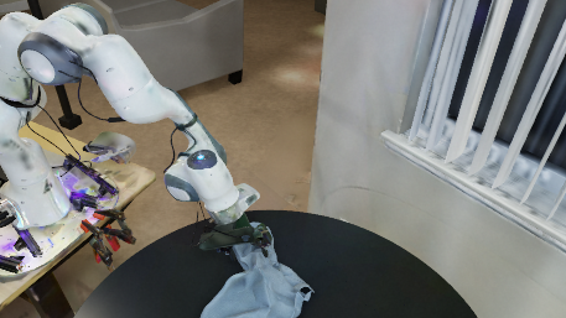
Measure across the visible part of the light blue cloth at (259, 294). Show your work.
Actual size ≈ 20.7 cm
Edge pixels: (228, 279), (299, 313)
Apparent size = √((299 − 228)² + (313 − 279)²) = 79 px
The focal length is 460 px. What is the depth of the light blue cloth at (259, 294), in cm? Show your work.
Distance = focal length × actual size / apparent size = 460 × 20.7 / 79 = 120.5 cm
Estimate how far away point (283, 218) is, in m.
1.463
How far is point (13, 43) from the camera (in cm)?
93.5
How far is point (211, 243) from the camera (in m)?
1.095
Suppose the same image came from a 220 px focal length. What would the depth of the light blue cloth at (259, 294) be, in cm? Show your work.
Distance = focal length × actual size / apparent size = 220 × 20.7 / 79 = 57.6 cm
